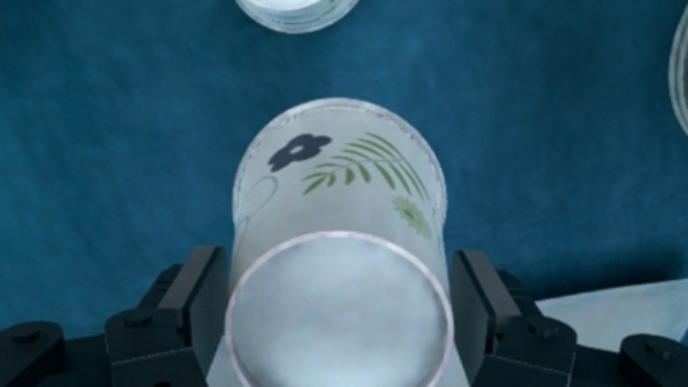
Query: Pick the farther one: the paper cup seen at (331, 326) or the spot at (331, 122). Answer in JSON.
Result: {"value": "spot at (331, 122)"}
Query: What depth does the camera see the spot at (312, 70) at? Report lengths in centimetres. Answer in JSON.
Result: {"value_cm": 30.3}
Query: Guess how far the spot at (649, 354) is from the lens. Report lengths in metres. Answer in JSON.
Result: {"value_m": 0.105}
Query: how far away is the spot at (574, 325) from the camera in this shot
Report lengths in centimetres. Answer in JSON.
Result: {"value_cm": 30.6}
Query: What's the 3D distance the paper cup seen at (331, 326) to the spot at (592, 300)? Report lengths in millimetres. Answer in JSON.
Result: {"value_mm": 214}
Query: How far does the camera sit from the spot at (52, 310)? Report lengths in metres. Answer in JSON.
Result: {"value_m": 0.339}
